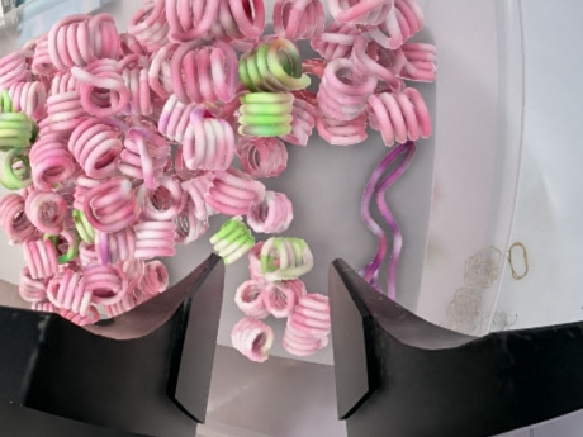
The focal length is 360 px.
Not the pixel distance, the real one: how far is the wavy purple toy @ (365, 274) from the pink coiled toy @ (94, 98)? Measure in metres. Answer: 0.256 m
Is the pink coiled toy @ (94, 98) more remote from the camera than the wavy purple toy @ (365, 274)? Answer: Nope
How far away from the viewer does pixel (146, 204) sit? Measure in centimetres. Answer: 26.5 cm
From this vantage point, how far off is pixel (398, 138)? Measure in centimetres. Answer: 21.9 cm
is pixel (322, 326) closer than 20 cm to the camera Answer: Nope
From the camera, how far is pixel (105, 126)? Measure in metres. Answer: 0.235 m
